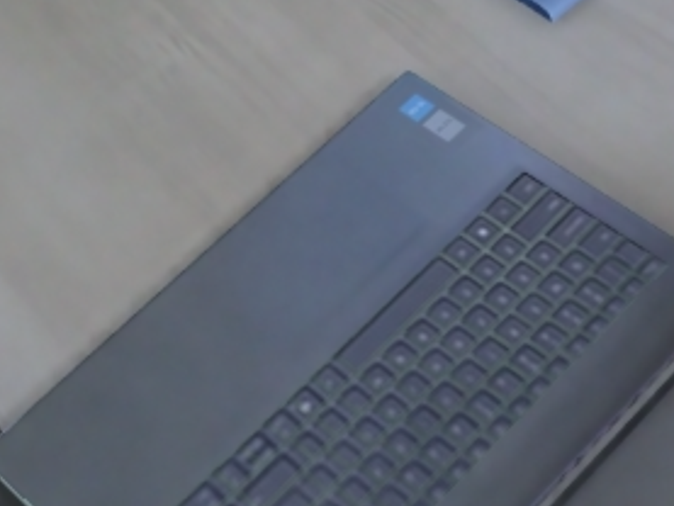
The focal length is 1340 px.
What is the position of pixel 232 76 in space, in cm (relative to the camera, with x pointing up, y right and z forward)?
(11.7, -7.0, 89.8)

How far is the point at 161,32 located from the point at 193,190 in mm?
138

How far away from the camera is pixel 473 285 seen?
0.774 meters

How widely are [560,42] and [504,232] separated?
0.539ft

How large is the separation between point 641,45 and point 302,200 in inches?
9.69

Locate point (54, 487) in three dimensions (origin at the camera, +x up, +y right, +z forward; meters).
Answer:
(-0.129, -0.155, 0.728)

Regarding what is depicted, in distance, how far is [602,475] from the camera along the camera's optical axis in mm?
674

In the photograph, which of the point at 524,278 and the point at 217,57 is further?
the point at 217,57

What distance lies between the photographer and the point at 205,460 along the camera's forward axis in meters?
0.728

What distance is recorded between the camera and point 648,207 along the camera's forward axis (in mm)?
813

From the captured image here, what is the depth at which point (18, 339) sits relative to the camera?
0.800 metres

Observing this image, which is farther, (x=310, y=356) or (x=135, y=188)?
(x=135, y=188)

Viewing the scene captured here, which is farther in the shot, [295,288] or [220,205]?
[220,205]

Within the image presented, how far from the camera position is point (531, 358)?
0.744 m

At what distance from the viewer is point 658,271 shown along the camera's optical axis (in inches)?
30.21

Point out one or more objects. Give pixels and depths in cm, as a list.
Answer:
- dark gray laptop [229, 497]: 71.5 cm

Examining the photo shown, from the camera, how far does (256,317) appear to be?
0.776m

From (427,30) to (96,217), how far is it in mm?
253
